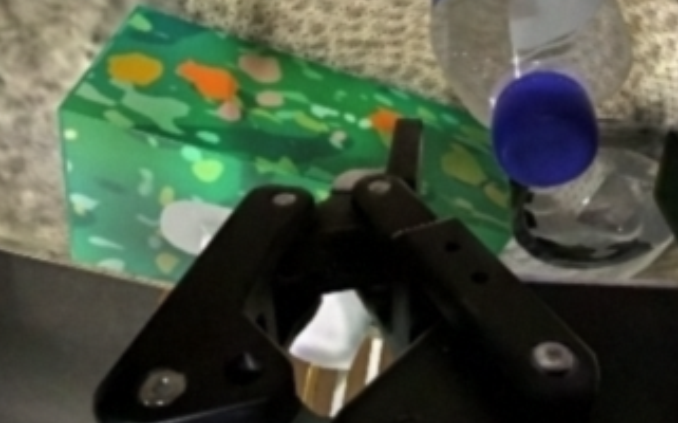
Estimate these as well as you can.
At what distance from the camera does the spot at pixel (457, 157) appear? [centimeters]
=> 34.2
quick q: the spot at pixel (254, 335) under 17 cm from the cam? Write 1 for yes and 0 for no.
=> 1
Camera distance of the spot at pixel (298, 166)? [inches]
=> 12.1
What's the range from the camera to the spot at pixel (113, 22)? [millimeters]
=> 372
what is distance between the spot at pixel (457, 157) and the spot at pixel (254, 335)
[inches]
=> 10.7
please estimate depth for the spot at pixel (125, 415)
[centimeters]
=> 7.8
